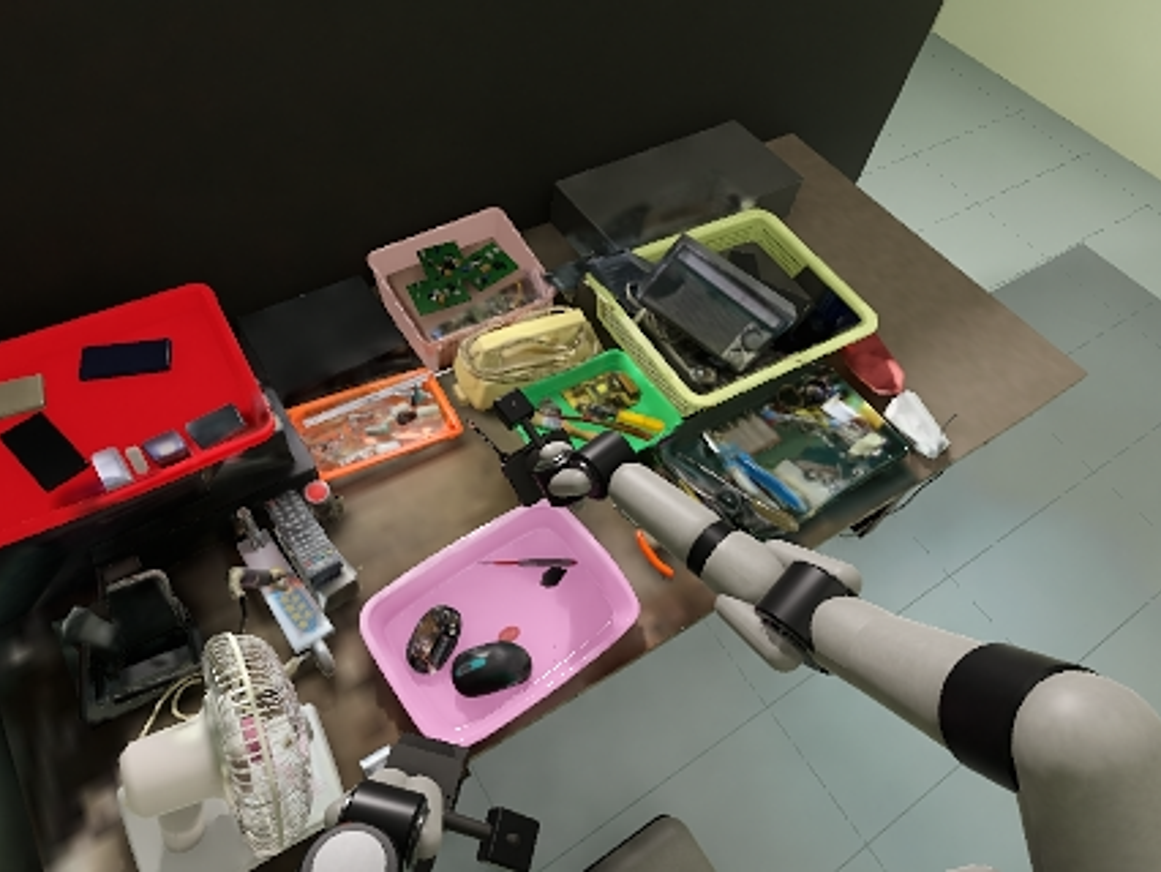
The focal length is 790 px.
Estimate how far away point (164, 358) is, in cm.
97.2
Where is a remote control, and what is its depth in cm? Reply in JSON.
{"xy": [312, 543], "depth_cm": 96.7}
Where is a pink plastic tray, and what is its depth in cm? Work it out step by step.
Location: (562, 628)
Opposite edges: (394, 689), (604, 549)
Apparent size = sqrt((604 - 394)^2 + (689 - 549)^2) = 252 px
True size: about 31.4 cm
Distance = focal length * true size / apparent size = 790 * 31.4 / 252 = 98.4 cm
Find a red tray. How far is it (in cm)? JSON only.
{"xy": [132, 418], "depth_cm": 93.2}
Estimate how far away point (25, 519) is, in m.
0.848
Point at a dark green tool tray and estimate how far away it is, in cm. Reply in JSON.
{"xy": [753, 434], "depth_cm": 119.8}
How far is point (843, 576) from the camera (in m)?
0.702
